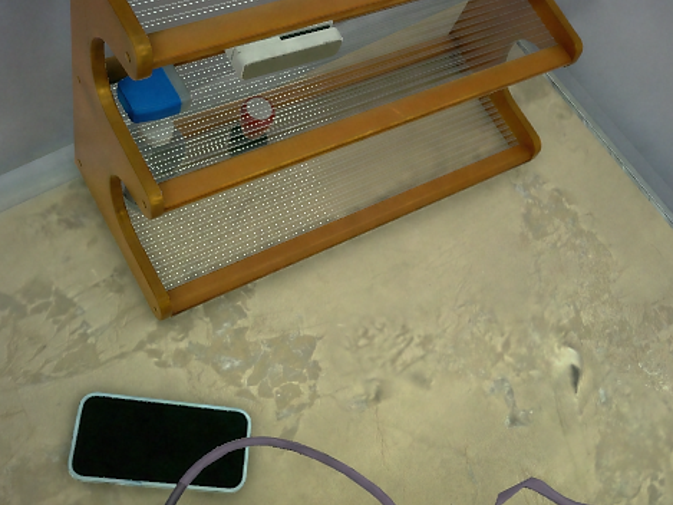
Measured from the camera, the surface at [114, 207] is 73 cm away.
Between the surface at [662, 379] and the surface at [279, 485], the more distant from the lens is the surface at [662, 379].
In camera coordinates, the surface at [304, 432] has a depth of 75 cm.
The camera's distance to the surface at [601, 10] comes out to 99 cm.
